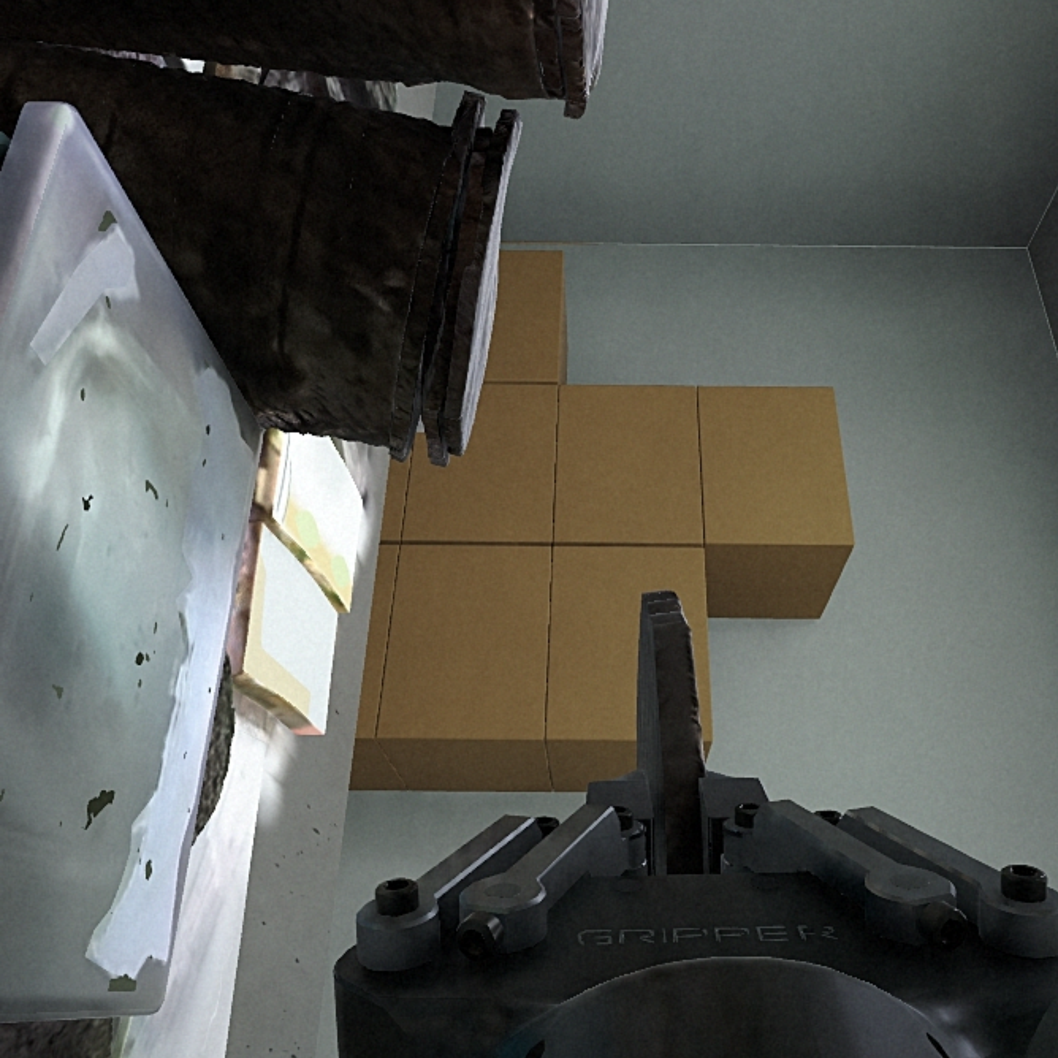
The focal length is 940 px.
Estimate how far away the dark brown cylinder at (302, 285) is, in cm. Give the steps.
Physical span ≈ 19.5 cm
Endpoints: (284, 433), (327, 96)
Span in the image = √((327 − 284)² + (433 − 96)²) = 340 px
Distance = focal length × physical span / span in the image = 940 × 19.5 / 340 = 53.9 cm
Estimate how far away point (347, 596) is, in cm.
128.8
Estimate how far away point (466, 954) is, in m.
0.11
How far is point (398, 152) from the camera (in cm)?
50.6
